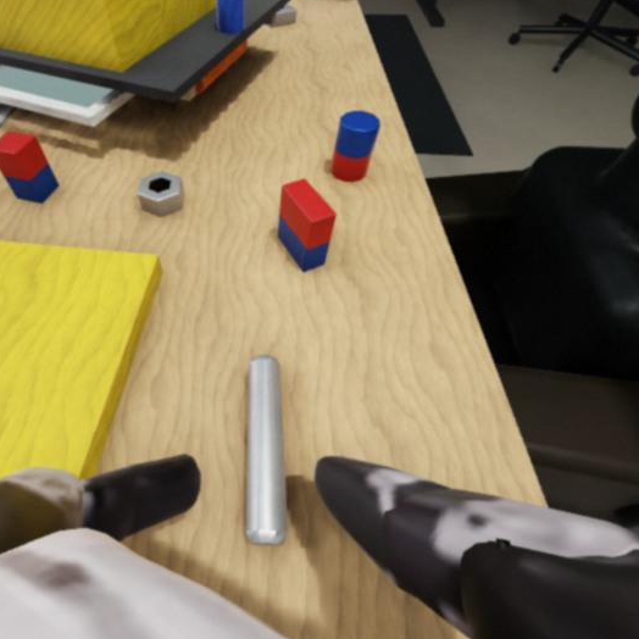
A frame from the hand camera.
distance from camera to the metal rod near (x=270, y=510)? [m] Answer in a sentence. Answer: The metal rod near (x=270, y=510) appears at a camera distance of 0.11 m.
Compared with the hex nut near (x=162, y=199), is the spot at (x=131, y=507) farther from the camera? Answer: no
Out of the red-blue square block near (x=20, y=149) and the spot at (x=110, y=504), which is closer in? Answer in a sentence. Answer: Comparing the red-blue square block near (x=20, y=149) and the spot at (x=110, y=504), the smaller distance from the camera belongs to the spot at (x=110, y=504).
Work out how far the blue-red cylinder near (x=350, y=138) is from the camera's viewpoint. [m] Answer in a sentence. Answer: By my estimate, the blue-red cylinder near (x=350, y=138) is 0.19 m from the camera.
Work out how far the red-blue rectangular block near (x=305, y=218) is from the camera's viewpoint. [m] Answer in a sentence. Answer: The red-blue rectangular block near (x=305, y=218) has a depth from the camera of 0.15 m.
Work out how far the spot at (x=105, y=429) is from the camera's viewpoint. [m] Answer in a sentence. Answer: The spot at (x=105, y=429) lies at roughly 0.12 m from the camera.
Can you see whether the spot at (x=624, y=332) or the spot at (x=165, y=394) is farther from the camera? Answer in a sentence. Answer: Comparing the spot at (x=624, y=332) with the spot at (x=165, y=394), the object at greater depth is the spot at (x=624, y=332).
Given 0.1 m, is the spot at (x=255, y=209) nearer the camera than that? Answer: no
